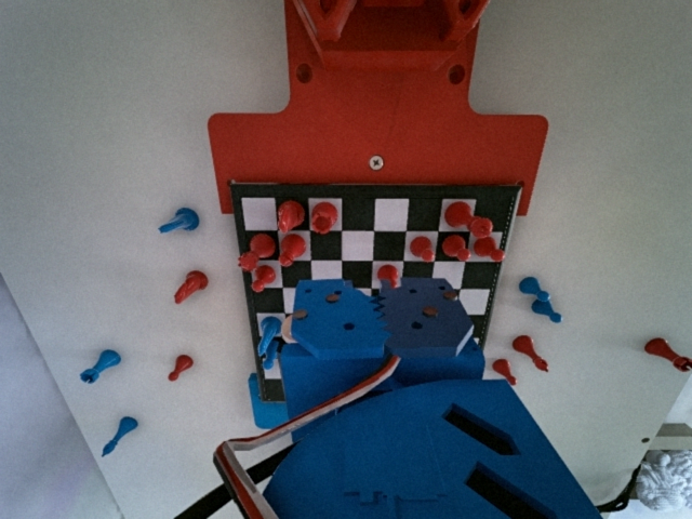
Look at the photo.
**Question:** Distance of the red pawn seen at x=418, y=250 from the lens (inches)?
**Answer:** Looks like 7.1 inches.

**Question:** Distance of point x=568, y=241 from the lens (inches)?
**Answer:** Looks like 8.1 inches.

**Question:** Distance of the red knight seen at x=288, y=220 from the lens (inches)?
**Answer:** Looks like 6.2 inches.

**Question:** Distance of the blue pawn seen at x=540, y=307 from the lens (inches)?
**Answer:** Looks like 8.6 inches.

**Question:** Distance of the blue rook seen at x=105, y=356 from the lens (inches)?
**Answer:** Looks like 9.4 inches.

**Question:** Distance of point x=600, y=40 from the lens (inches)?
**Answer:** Looks like 6.3 inches.

